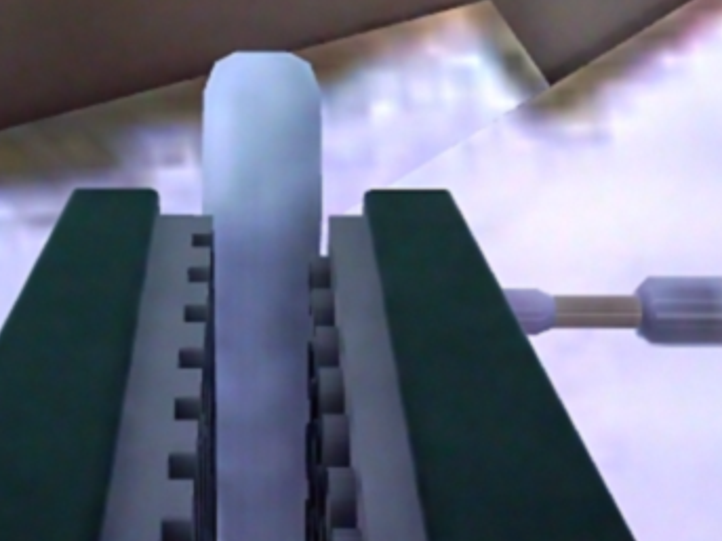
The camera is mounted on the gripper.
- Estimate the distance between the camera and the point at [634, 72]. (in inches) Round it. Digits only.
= 4
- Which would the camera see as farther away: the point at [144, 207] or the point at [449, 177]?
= point at [449, 177]
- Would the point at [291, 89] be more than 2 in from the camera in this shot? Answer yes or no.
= yes
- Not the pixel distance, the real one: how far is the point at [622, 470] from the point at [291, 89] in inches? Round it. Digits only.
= 2
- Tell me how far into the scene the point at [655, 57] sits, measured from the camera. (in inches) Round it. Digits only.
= 4
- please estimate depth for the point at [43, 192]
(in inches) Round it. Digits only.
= 4
